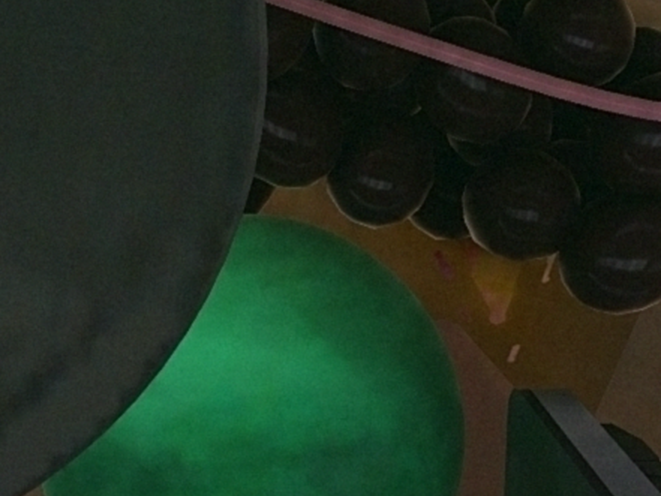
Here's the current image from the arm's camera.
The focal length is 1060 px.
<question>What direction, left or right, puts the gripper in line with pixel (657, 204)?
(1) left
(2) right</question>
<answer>(2)</answer>
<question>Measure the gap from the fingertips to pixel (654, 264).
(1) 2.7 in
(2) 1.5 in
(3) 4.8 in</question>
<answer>(1)</answer>
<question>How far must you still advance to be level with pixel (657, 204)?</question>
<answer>0.5 in</answer>
